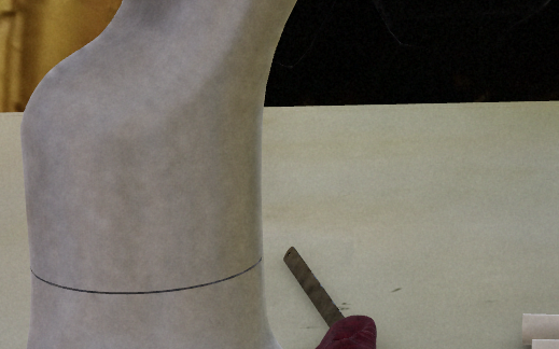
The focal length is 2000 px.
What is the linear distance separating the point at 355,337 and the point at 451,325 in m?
0.125

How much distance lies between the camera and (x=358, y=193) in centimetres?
160.5

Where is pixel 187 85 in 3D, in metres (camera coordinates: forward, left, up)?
(0.877, 0.040, 0.039)

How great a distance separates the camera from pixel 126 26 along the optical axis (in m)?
0.919

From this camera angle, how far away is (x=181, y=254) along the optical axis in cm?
89.2

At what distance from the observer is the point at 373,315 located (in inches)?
51.48

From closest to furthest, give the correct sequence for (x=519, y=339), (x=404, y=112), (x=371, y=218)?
(x=519, y=339)
(x=371, y=218)
(x=404, y=112)

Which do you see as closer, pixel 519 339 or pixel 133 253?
pixel 133 253

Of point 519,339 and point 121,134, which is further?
point 519,339

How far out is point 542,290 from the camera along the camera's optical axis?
134.3 centimetres

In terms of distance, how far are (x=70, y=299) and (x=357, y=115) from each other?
3.256 ft

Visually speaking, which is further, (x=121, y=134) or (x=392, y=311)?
(x=392, y=311)

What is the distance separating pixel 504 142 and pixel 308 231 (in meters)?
0.308

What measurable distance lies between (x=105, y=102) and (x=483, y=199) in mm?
732

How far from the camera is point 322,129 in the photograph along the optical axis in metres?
1.826

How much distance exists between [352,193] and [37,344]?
0.711 m

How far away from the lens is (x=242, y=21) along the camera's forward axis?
880 mm

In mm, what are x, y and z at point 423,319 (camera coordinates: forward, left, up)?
(1295, -94, -94)

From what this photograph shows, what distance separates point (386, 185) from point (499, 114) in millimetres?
267

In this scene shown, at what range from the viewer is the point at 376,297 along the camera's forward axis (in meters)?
1.342

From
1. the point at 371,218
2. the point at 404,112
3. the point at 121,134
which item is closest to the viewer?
the point at 121,134

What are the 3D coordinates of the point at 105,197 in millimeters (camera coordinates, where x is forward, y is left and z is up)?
(883, 77, -10)

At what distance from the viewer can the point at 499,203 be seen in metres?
1.559
